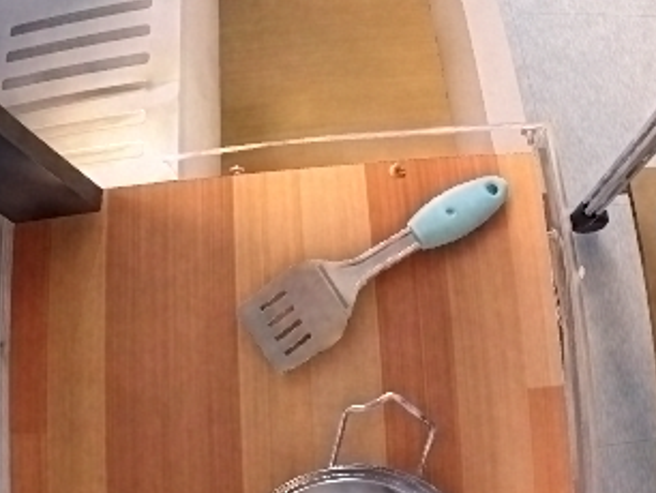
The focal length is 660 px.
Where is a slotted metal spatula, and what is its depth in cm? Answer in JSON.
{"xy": [335, 290], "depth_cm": 25.4}
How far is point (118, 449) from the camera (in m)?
0.272
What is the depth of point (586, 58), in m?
0.829
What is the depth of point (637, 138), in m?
0.538
